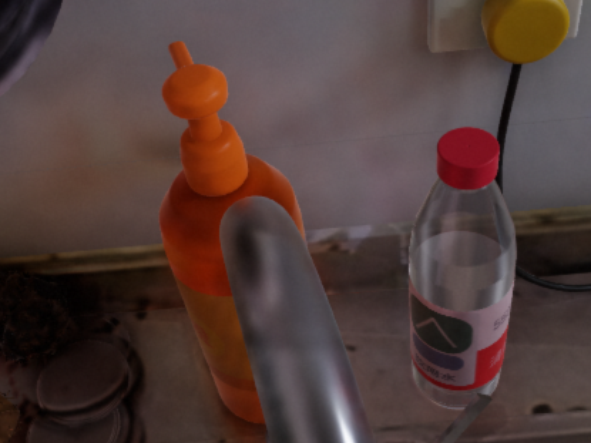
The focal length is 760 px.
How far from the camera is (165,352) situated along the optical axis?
581 millimetres

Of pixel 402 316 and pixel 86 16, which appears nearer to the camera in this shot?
pixel 86 16

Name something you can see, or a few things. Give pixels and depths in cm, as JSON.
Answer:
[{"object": "steel wool scrubber", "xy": [6, 311], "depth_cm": 55.7}, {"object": "black cord", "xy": [576, 288], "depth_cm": 54.5}, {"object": "clear bottle", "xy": [477, 241], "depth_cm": 39.3}]

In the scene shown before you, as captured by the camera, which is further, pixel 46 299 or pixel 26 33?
pixel 46 299

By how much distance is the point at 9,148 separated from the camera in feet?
1.69

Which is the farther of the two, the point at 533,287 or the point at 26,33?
the point at 533,287

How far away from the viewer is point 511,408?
20.16 inches

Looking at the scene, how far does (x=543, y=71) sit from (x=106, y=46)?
0.884 feet

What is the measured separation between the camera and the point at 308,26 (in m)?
0.45

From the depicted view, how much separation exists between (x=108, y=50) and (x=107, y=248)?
18.3 centimetres

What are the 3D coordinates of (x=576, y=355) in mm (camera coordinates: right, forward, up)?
(200, 533, -96)

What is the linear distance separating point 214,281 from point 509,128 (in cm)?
23.1

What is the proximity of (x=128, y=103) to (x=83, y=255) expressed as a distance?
6.07 inches

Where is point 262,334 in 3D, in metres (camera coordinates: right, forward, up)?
(-0.008, 0.187, -0.028)

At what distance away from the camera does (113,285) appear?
0.61 meters

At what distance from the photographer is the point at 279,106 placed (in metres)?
0.49

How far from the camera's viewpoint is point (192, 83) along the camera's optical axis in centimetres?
35.3

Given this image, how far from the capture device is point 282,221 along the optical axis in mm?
220
